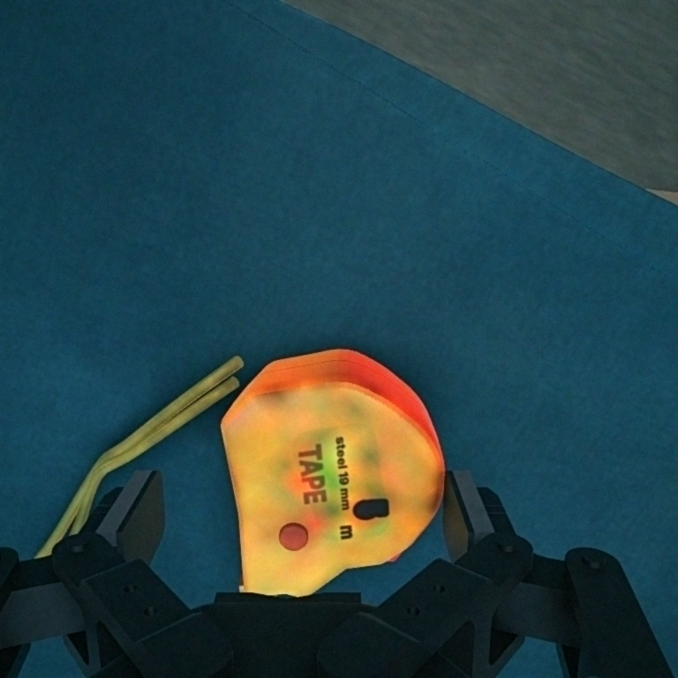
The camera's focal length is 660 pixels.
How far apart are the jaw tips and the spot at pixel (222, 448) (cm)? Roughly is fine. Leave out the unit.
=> 4
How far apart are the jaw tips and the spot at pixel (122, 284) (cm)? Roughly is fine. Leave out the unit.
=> 9
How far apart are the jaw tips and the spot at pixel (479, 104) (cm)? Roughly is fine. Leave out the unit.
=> 13
